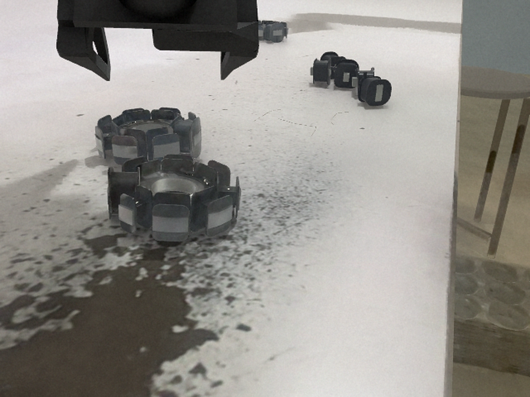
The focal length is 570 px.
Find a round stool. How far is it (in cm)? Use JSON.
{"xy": [479, 80], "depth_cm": 180.8}
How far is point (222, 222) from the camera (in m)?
0.351
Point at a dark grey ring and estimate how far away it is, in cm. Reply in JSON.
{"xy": [156, 198], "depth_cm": 34.2}
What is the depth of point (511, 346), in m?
1.412
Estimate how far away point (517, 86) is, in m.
1.761
